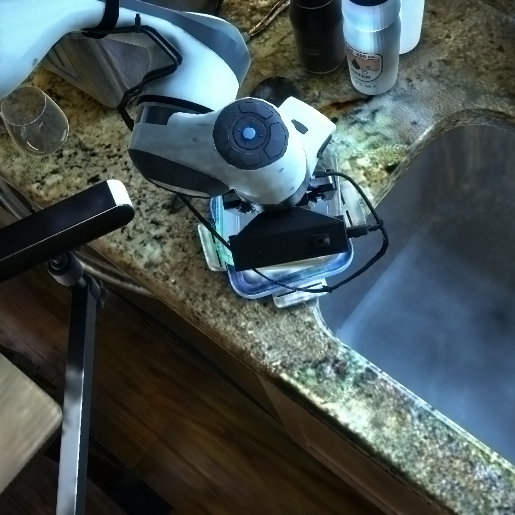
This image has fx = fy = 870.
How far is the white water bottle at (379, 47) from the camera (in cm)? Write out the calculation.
Actual span ≈ 7.2 cm
Edge pixels: (345, 47), (399, 47)
Apparent span = 399 - 345 = 54 px
Distance = focal length * actual span / apparent span = 870 * 7.2 / 54 = 116.0 cm
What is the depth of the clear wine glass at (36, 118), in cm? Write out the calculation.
Actual span ≈ 8.0 cm
Edge pixels: (12, 139), (55, 103)
Apparent span = sqrt((55 - 12)^2 + (139 - 103)^2) = 56 px
Distance = focal length * actual span / apparent span = 870 * 8.0 / 56 = 124.3 cm
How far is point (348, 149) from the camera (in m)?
1.22
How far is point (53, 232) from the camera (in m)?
0.78
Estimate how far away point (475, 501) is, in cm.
101.1
